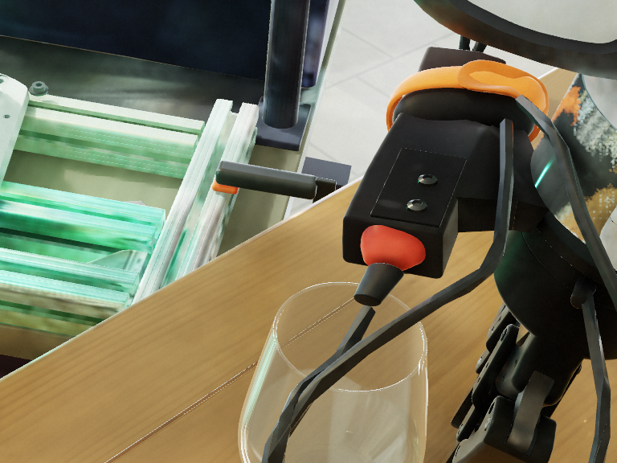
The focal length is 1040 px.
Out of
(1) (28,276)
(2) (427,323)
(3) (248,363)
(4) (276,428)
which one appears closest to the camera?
(4) (276,428)

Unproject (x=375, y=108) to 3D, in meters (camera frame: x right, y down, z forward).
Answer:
(0.157, -0.287, 2.430)

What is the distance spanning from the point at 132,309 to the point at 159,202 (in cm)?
24.5

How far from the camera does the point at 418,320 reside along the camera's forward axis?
13.09 inches

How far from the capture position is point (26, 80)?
966 millimetres

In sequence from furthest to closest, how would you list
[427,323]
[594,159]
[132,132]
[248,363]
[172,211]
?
[132,132] > [172,211] > [427,323] > [248,363] > [594,159]

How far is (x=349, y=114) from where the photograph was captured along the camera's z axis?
7.875 ft

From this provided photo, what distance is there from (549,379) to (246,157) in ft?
1.602

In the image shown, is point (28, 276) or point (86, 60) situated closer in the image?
point (28, 276)

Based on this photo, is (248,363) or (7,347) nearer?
(248,363)

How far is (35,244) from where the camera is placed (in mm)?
772

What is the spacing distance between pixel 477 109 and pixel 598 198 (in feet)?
0.233

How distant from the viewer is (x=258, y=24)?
3.151ft

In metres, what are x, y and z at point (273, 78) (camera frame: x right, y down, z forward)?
(-0.030, -0.132, 0.899)

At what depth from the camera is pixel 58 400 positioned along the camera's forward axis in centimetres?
55.3

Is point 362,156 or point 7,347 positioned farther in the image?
point 362,156

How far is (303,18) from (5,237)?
0.985 ft

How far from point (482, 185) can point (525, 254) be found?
4.5 centimetres

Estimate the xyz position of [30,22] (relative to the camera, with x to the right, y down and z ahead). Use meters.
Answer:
(-0.269, -0.202, 1.003)

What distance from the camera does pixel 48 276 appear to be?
0.724 metres

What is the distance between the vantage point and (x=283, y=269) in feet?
2.140

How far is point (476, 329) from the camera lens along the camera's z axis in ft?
2.061

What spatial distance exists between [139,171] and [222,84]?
0.522ft
